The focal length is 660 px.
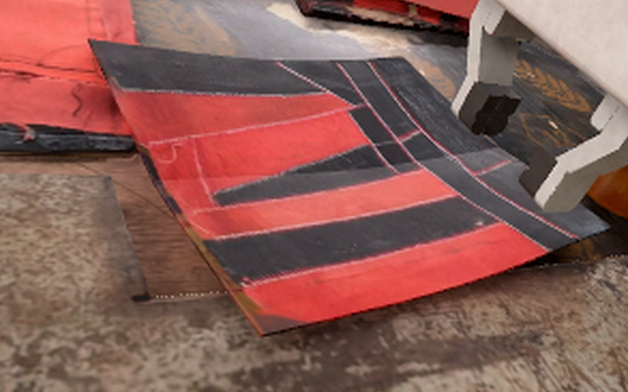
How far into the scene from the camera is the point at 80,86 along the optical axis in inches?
13.89

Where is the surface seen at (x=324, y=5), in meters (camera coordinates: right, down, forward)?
(0.009, -0.152, 0.528)

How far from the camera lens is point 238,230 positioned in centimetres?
29.4

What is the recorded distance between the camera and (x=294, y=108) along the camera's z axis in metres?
0.403

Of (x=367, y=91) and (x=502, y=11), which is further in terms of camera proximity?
(x=367, y=91)

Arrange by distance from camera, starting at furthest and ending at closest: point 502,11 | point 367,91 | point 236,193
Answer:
point 367,91, point 236,193, point 502,11

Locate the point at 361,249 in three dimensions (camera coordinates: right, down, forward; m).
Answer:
(0.022, 0.025, 0.308)

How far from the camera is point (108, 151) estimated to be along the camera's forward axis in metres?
0.331

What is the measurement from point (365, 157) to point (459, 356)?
154 millimetres

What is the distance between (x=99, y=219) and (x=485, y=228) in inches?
7.73

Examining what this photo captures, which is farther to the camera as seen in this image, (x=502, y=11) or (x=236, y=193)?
(x=236, y=193)

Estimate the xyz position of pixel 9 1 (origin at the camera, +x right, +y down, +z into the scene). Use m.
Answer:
(-0.169, -0.109, 0.381)

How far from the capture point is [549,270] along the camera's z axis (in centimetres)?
34.5

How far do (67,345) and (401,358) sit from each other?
0.406 feet

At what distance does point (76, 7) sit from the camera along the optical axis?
1.319 feet

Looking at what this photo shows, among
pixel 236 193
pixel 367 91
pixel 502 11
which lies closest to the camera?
pixel 502 11

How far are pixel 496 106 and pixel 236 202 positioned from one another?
0.430 ft

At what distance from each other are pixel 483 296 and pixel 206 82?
195 mm

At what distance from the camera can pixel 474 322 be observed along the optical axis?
0.965ft

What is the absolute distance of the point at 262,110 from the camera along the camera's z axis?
38.7cm

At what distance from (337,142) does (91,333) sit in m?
0.203

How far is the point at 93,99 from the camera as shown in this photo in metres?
0.351
